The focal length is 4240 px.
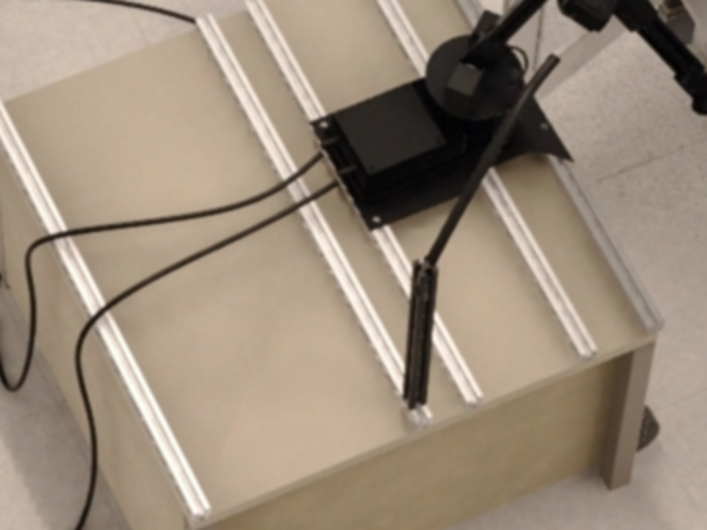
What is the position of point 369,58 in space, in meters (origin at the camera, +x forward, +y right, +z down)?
(4.686, 0.017, -0.228)

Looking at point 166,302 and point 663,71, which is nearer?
point 166,302

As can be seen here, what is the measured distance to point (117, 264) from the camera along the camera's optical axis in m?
4.544

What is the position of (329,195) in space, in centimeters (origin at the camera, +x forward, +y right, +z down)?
(459.5, -2.6, -7.6)

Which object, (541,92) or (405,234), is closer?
(405,234)

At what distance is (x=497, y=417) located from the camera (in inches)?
180.44

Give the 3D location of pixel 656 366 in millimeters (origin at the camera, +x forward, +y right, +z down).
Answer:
(4902, 351, 117)

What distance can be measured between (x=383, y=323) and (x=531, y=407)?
0.205 metres

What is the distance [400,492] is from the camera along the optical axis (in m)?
4.630

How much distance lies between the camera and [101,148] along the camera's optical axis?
4.617 m

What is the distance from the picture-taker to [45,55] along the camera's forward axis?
509.4cm

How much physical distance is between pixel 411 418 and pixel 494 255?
0.732 feet

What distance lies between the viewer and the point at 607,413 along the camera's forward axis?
4.707m

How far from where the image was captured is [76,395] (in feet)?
15.627

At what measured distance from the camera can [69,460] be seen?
189.73 inches

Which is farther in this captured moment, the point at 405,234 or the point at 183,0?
the point at 183,0

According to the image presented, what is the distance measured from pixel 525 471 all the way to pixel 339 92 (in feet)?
1.553

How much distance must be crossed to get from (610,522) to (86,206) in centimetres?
71.3

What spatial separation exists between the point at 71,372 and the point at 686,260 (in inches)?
29.71

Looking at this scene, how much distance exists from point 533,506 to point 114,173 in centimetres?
62.8

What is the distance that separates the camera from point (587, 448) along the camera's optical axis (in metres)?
4.760
